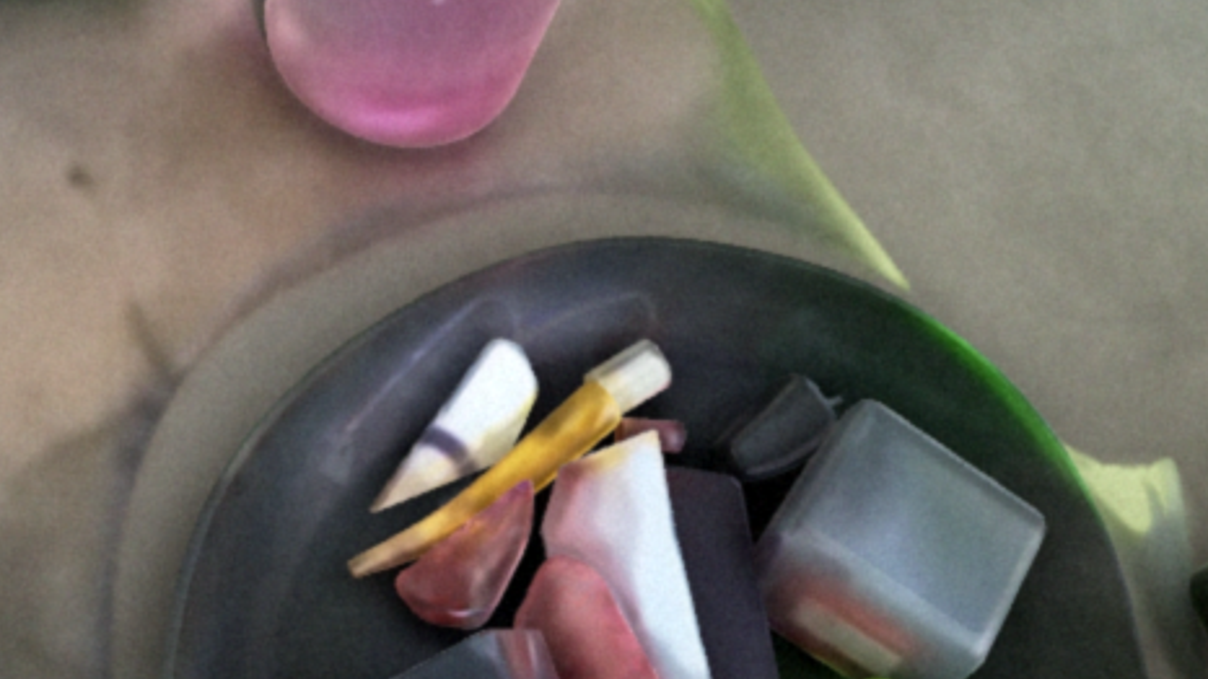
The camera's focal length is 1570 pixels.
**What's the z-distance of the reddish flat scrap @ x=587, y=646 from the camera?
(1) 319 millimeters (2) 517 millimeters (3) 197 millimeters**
1

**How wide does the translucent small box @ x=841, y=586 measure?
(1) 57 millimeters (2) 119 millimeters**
1

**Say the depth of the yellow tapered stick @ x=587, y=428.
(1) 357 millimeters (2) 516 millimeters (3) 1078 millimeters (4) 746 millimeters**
1

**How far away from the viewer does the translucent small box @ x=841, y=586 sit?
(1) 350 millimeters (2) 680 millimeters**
1

